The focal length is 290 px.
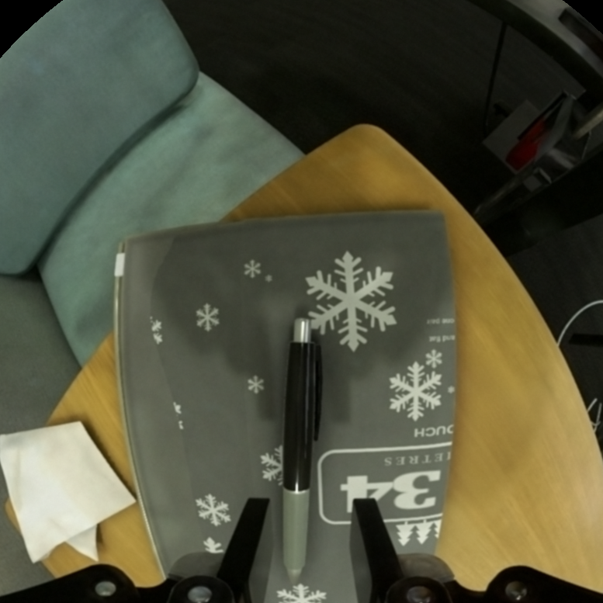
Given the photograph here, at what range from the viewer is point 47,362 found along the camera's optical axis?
0.414 meters

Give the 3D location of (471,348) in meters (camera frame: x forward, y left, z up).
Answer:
(0.127, -0.087, -0.022)

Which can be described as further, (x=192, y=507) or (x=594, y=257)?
(x=594, y=257)

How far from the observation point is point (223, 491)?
0.118m

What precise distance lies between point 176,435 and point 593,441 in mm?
281

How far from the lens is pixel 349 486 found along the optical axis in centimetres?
11.4

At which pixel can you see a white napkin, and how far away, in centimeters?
[43,500], 10.6 centimeters

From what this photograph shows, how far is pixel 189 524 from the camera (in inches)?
4.58

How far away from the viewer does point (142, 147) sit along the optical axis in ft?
1.652

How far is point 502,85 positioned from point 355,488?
1.795m

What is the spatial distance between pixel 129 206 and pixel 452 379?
60.6 cm

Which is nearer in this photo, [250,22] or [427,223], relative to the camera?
[427,223]

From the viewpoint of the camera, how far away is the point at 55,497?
109mm

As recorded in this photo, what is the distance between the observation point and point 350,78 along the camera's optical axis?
978 millimetres

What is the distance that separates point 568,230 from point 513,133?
0.511m

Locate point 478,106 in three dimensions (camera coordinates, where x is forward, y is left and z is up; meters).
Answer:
(0.928, -0.780, 0.920)

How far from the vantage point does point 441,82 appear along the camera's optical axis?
0.952 m

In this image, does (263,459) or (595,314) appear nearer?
(263,459)
